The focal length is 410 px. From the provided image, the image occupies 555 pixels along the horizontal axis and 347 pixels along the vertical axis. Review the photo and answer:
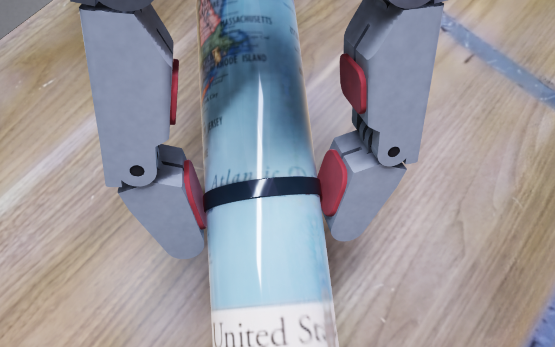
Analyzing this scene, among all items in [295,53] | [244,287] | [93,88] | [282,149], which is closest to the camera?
[93,88]

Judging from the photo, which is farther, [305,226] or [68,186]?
[68,186]

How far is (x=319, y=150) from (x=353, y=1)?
0.485 ft

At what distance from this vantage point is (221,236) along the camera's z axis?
0.196 m

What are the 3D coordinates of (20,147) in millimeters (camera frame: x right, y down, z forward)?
(-193, -20, 310)

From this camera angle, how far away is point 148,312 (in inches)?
11.01

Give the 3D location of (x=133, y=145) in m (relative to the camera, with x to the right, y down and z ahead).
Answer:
(-0.058, -0.011, 0.166)

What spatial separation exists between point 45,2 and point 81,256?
4.571 feet

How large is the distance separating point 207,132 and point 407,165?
17.7 centimetres

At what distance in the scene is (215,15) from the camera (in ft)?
0.752

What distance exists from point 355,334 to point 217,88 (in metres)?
0.189

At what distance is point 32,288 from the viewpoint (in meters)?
0.280

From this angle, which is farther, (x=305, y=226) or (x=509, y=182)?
(x=509, y=182)

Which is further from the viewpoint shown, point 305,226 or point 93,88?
point 305,226

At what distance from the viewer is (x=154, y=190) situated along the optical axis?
182mm

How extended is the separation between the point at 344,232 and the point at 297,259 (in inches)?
1.58

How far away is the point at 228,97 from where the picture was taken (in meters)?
0.212

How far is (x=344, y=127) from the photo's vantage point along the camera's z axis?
33.1 centimetres

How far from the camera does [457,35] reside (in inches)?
14.41

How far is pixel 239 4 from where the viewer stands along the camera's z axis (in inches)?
8.92

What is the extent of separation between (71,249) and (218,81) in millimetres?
168

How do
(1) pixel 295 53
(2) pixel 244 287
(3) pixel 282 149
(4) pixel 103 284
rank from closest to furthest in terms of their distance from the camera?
(2) pixel 244 287 < (3) pixel 282 149 < (1) pixel 295 53 < (4) pixel 103 284

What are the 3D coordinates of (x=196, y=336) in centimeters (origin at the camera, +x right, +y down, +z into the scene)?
(-5.4, 10.9, 27.7)
